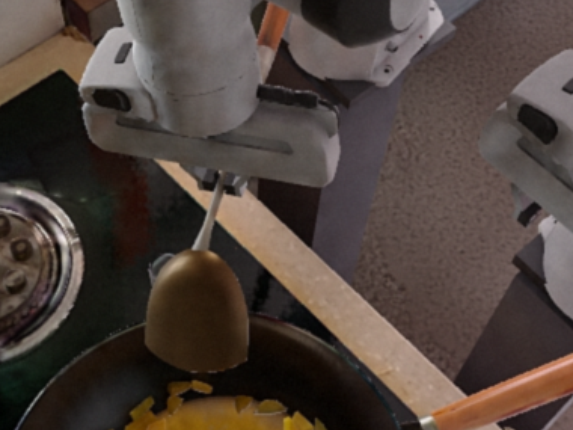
Let me know the depth of the black wok seen at 70,426. (in centimetres) Round it.
Seen from the camera, the black wok seen at 70,426 lies at a depth of 87 cm.
If I'm looking through this camera, how far away is the spatula seen at 205,299? (in centimetres) Round it.
Relative to the camera, the spatula seen at 205,299 sits at a depth of 77 cm.
how much behind the surface at 148,163 is the surface at 388,305
(in centimetres) Round it.
The distance from the camera to the surface at 388,305 minus the distance to the surface at 148,163 comes out to 77 cm.
dist the black wok seen at 70,426 to the spatula seen at 205,299? (in centimetres) Round it.
The segment joining the black wok seen at 70,426 and the spatula seen at 205,299 has a length of 20 cm.
Estimate the distance from the camera to the surface at 374,6. (in centimetres) Round it.
From the viewpoint of this photo, the surface at 374,6 is 60 cm away.
checking depth order, the surface at 305,207 or the surface at 558,169 nearer the camera?
For the surface at 305,207 versus the surface at 558,169, closer to the camera is the surface at 558,169.
Please verify whether the lens is less than 150 cm from the surface at 480,77.
No.
Compute the depth of the surface at 486,272 in camera coordinates. (in centimetres) Round it.
In this image, the depth of the surface at 486,272 is roughly 199 cm.
